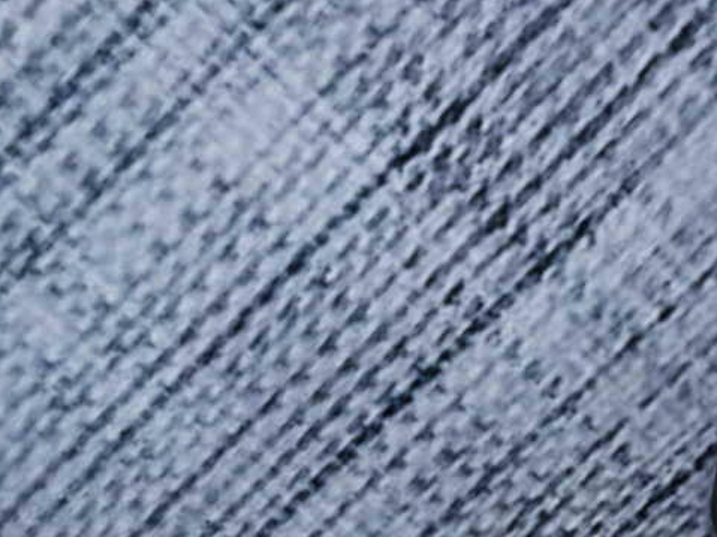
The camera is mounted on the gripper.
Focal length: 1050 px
[request] Next, the distance between the spot at pixel [60, 343] and the spot at pixel [333, 74].
[a] 3.8 centimeters
[b] 2.2 centimeters
[reply] a
[request] Could you work out the distance between the spot at pixel [160, 486] and the spot at pixel [612, 516]?
[a] 3.1 centimeters
[b] 4.9 centimeters
[reply] b
[request] is the spot at pixel [147, 14] closer than 17 centimeters to the camera
[a] Yes
[b] No
[reply] a
